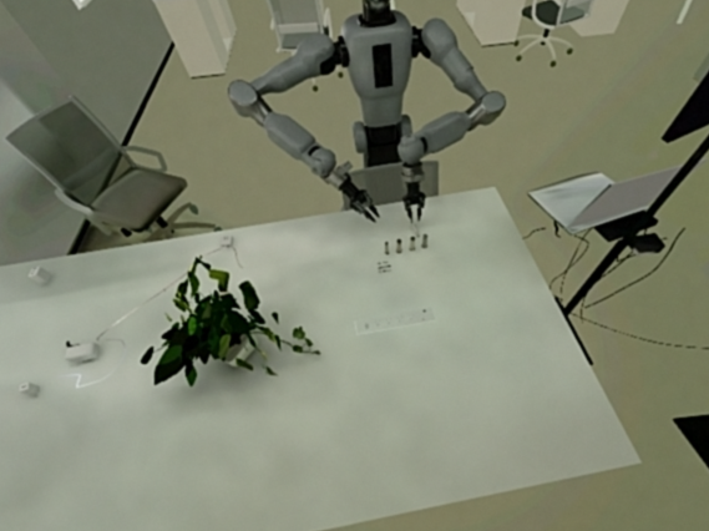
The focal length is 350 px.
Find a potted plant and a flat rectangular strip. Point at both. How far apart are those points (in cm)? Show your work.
Potted plant: at (234, 333), depth ≈ 106.7 cm
Flat rectangular strip: at (368, 325), depth ≈ 125.5 cm
Difference in the image plane ≈ 40.6 cm
Depth difference = 125.5 - 106.7 = 18.8 cm
Total distance = √(difference in the image plane² + depth difference²) = √(40.6² + 18.8²) = 44.7 cm
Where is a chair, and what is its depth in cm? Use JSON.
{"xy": [122, 186], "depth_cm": 215.9}
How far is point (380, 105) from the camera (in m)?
1.441
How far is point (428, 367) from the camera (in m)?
1.161
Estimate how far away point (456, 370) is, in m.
1.149
